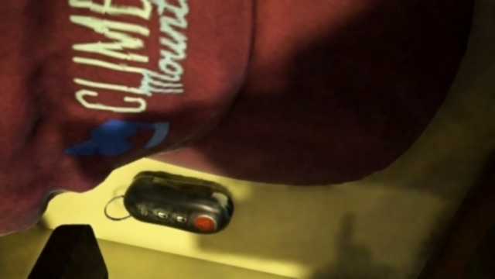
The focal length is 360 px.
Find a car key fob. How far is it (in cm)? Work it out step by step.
Pixel: (155, 196)
Edge pixels: (166, 226), (173, 180)
Span in the image = √((173 - 166)² + (226 - 180)²) = 47 px
Actual span ≈ 2.9 cm
Depth = focal length × actual span / span in the image = 360 × 2.9 / 47 = 22.2 cm
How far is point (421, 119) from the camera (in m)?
0.139
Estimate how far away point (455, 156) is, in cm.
17.8
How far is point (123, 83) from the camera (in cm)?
11.2
